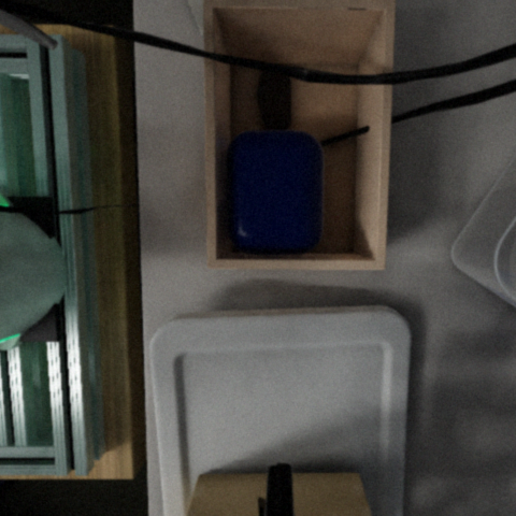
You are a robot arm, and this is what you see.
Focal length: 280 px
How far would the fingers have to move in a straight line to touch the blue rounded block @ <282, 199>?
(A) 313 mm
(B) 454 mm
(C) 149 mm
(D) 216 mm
(C) 149 mm
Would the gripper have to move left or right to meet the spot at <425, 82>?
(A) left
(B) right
(B) right
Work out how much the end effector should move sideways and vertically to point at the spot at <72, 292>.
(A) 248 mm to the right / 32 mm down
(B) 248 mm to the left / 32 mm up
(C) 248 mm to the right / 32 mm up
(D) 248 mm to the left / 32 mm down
(B) 248 mm to the left / 32 mm up
